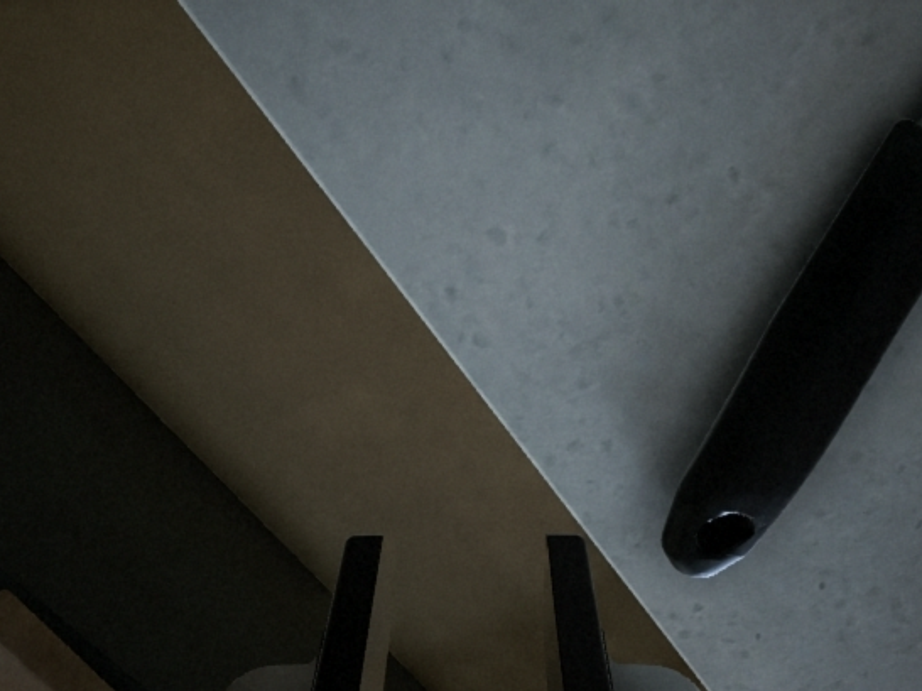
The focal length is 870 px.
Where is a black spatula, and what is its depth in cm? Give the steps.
Pixel: (889, 279)
Opposite edges: (809, 260), (904, 319)
Span in pixels = √((904 - 809)² + (319 - 260)²) = 112 px
Real span ≈ 2.6 cm
Distance from the camera = focal length × real span / span in pixels = 870 × 2.6 / 112 = 20.2 cm
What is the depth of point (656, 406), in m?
0.232
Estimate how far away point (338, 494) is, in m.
0.486
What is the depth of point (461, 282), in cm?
21.5
